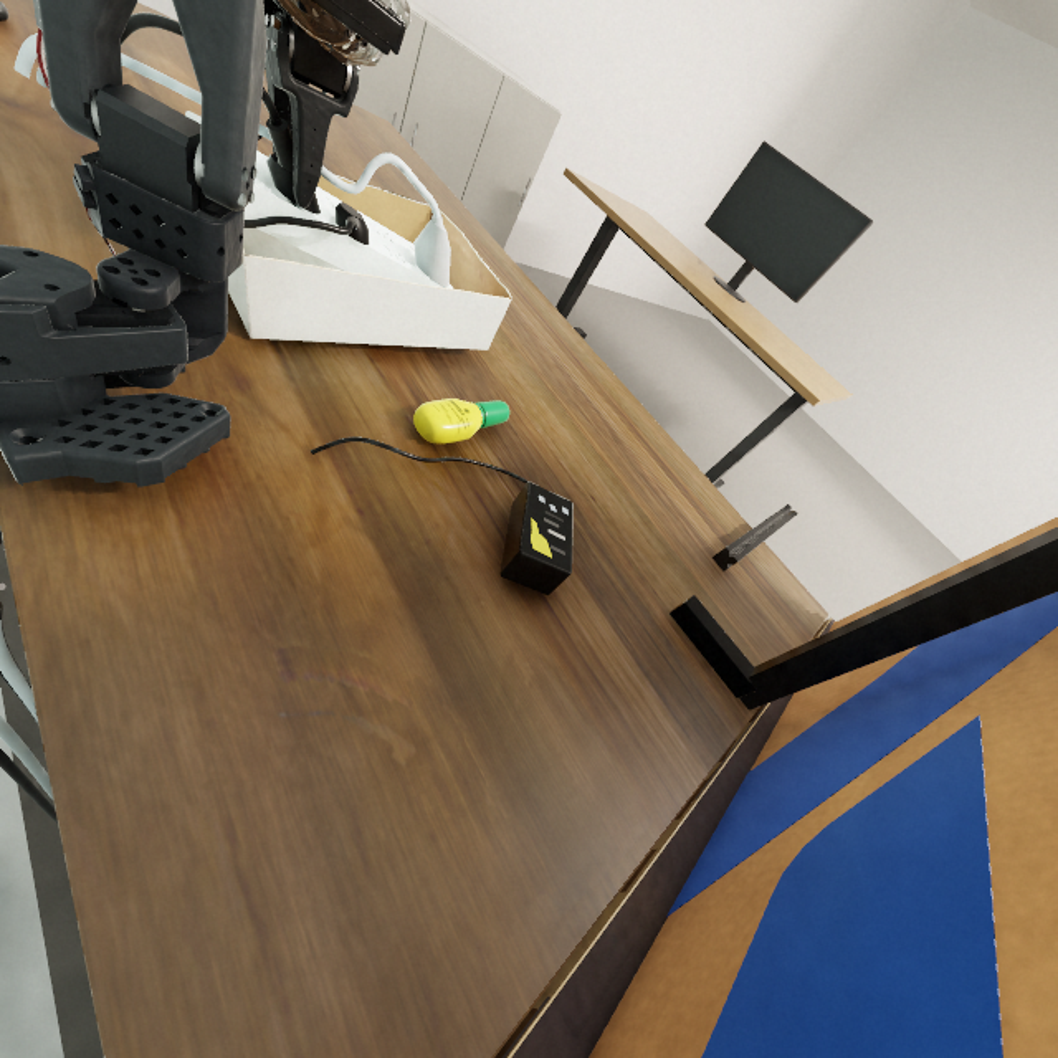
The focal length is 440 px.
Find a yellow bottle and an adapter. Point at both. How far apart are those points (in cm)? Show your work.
Yellow bottle: pixel (457, 424), depth ≈ 35.7 cm
Adapter: pixel (538, 554), depth ≈ 29.9 cm
Difference in the image plane ≈ 12.2 cm
Depth difference = 35.7 − 29.9 = 5.8 cm
Total distance = √(difference in the image plane² + depth difference²) = √(12.2² + 5.8²) = 13.5 cm
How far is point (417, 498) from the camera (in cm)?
32.1
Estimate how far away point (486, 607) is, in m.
0.292
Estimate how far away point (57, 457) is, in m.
0.188
